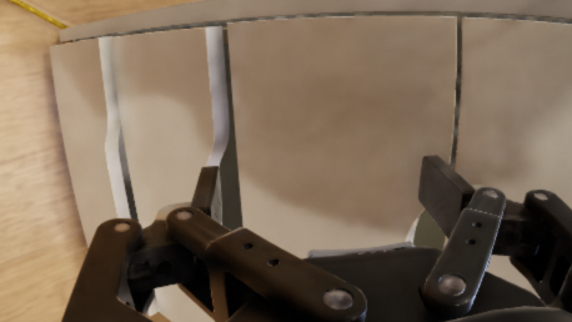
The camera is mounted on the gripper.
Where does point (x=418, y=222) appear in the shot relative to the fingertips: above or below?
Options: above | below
below
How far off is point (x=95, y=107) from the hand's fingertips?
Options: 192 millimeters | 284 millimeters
284 millimeters
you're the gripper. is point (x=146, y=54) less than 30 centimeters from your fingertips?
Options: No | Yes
Yes
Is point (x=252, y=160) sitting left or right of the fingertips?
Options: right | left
left
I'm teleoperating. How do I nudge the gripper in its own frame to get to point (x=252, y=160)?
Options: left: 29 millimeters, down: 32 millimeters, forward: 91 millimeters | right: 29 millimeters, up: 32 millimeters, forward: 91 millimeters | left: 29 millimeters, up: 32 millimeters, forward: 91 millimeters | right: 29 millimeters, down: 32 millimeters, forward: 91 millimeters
left: 29 millimeters, down: 32 millimeters, forward: 91 millimeters
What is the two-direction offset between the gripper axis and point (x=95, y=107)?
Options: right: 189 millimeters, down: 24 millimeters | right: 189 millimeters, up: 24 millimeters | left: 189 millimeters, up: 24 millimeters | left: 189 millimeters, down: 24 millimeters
left: 189 millimeters, down: 24 millimeters
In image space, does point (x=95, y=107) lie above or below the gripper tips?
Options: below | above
above
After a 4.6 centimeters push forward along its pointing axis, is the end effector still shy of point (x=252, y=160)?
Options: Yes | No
Yes
